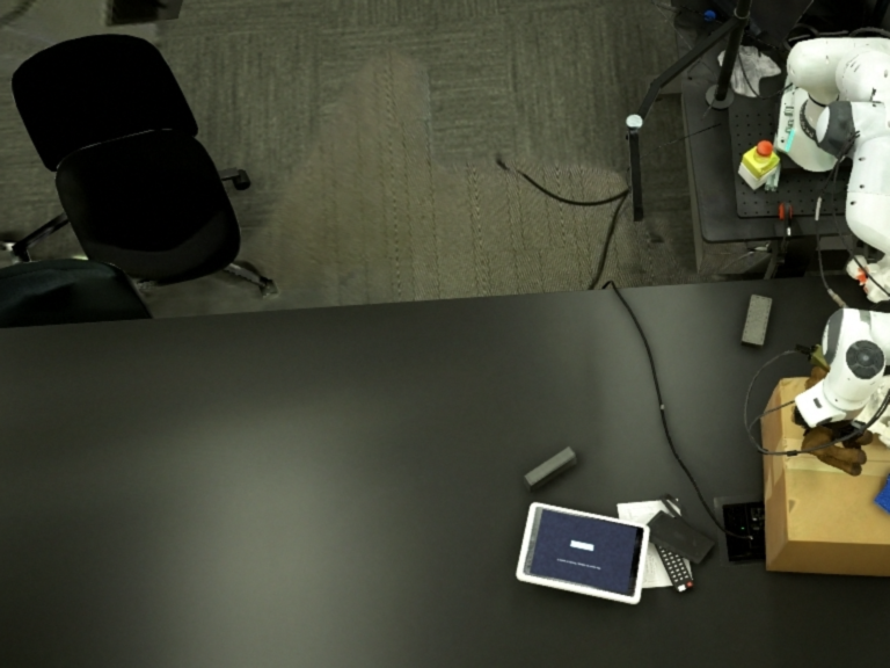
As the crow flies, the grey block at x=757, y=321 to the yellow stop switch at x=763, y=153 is 40 centimeters.
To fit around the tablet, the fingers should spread 27 centimeters.
